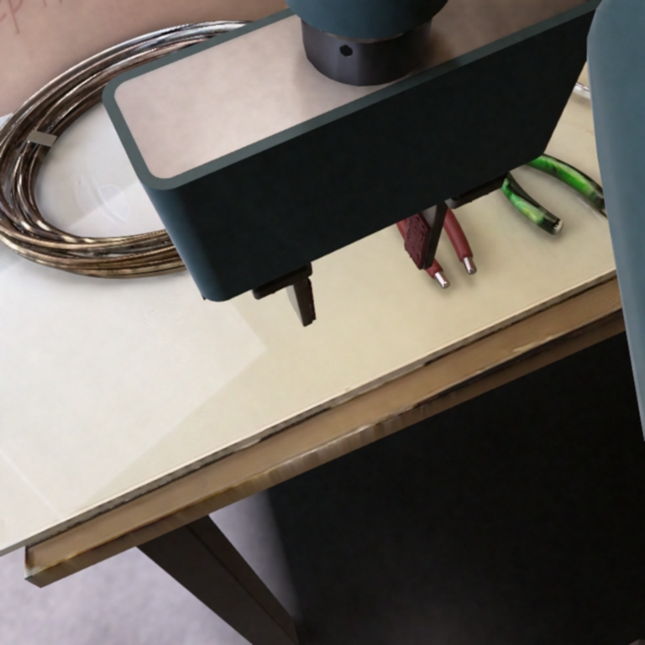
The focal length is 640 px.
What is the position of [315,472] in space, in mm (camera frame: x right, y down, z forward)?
(-12, 245, 1045)

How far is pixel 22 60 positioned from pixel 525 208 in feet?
1.943

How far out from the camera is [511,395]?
1.072 metres

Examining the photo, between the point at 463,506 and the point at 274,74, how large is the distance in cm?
89.2

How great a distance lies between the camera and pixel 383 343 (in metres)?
0.476

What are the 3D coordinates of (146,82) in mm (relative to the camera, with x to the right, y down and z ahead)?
(-51, -70, 185)

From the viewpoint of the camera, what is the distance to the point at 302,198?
0.202m

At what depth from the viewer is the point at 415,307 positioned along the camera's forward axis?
0.491 meters

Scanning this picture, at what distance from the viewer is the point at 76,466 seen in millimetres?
453

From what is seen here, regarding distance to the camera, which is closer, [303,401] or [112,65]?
[303,401]

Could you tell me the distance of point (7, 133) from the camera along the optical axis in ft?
2.309

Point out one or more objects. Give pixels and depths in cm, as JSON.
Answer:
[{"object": "red handled pliers", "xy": [458, 242], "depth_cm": 49.5}, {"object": "green handled pliers", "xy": [572, 178], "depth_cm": 52.9}]

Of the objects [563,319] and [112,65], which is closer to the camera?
[563,319]

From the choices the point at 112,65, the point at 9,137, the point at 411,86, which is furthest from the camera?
the point at 112,65

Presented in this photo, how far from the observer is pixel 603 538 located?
91.3 centimetres

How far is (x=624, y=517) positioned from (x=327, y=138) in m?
0.925

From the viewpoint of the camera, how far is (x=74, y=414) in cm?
48.1
